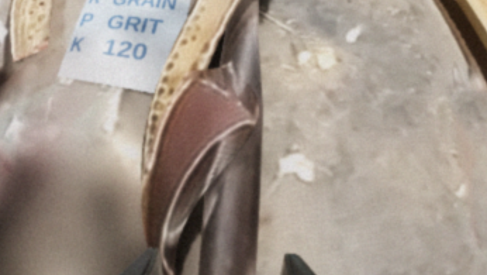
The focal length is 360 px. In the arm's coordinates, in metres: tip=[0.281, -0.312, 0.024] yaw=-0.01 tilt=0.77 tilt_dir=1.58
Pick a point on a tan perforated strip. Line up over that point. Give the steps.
Tan perforated strip: at (211, 20)
Where the gripper would land: (221, 268)
Error right in the picture ≈ -0.009 m
Error up in the picture ≈ 0.112 m
Picture right, in the arm's axes = (cos(yaw), sin(yaw)) = (cos(-0.01), sin(-0.01)) = (1.000, -0.010)
Picture up, in the arm's axes = (-sin(yaw), cos(yaw)) = (0.010, 1.000)
Move = error right × picture right + error up × picture up = -0.009 × (1.000, -0.010) + 0.112 × (0.010, 1.000) = (-0.008, 0.112) m
Goal = tip + move = (0.281, -0.312) + (-0.008, 0.112) = (0.273, -0.200) m
Distance to move = √((-0.008)² + 0.112²) = 0.112 m
Lined up to begin with (within 0.02 m)? 0.112 ≥ 0.02, so no
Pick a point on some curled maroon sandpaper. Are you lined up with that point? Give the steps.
Curled maroon sandpaper: at (190, 157)
Where the gripper would land: (221, 268)
Error right in the picture ≈ -0.014 m
Error up in the picture ≈ 0.046 m
Picture right, in the arm's axes = (cos(yaw), sin(yaw)) = (cos(-0.01), sin(-0.01)) = (1.000, -0.010)
Picture up, in the arm's axes = (-sin(yaw), cos(yaw)) = (0.010, 1.000)
Move = error right × picture right + error up × picture up = -0.014 × (1.000, -0.010) + 0.046 × (0.010, 1.000) = (-0.014, 0.046) m
Goal = tip + move = (0.281, -0.312) + (-0.014, 0.046) = (0.267, -0.266) m
Distance to move = √((-0.014)² + 0.046²) = 0.048 m
Lined up (within 0.02 m)? 0.048 ≥ 0.02, so no
